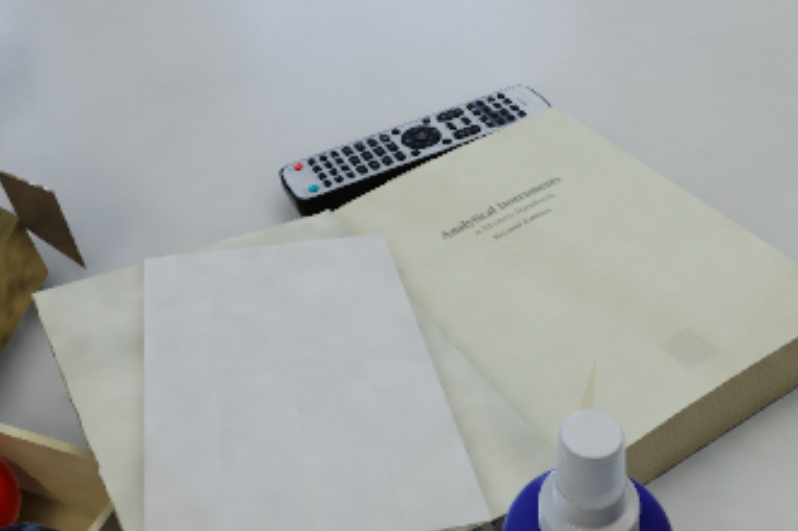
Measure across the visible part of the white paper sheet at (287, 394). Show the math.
Real size ≈ 13.8 cm
Edge pixels: (144, 422), (434, 367)
Size in the image = √((434 - 144)² + (422 - 367)²) = 295 px
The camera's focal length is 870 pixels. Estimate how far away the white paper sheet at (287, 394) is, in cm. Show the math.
Depth = focal length · real size / size in the image = 870 · 13.8 / 295 = 40.7 cm
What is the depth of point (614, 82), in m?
0.70
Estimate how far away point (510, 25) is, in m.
0.79
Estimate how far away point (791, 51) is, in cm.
70.8
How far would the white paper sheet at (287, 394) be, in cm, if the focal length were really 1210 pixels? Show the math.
Depth = focal length · real size / size in the image = 1210 · 13.8 / 295 = 56.6 cm
